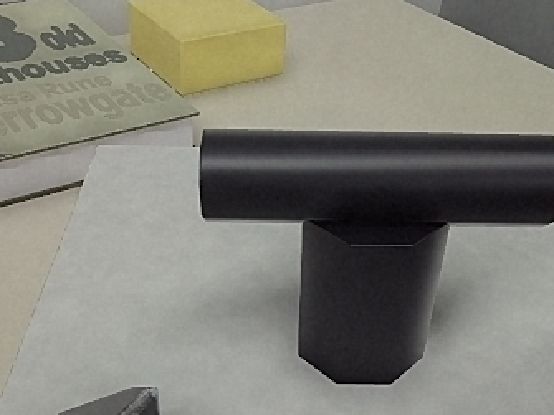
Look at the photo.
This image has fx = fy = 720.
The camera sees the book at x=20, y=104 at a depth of 48 cm.
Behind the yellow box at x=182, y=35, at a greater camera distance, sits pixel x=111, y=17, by 15 cm.
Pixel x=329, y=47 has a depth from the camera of 69 cm.
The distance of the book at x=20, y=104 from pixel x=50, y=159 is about 6 cm.
